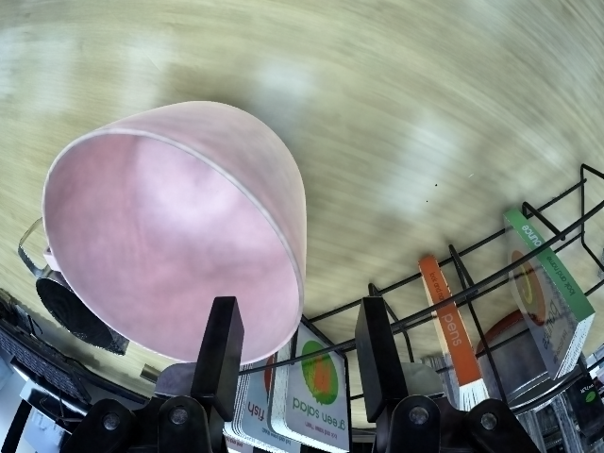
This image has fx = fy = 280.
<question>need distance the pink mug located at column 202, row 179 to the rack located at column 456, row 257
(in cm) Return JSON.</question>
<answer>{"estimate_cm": 17.2}</answer>
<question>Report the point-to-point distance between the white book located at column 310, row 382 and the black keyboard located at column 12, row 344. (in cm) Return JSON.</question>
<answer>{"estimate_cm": 51.8}</answer>
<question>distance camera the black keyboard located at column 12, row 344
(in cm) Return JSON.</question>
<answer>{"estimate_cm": 27.3}</answer>
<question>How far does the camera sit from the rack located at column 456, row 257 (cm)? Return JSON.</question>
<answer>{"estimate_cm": 16.9}</answer>
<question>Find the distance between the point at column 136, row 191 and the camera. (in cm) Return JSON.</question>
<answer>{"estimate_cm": 16.5}</answer>
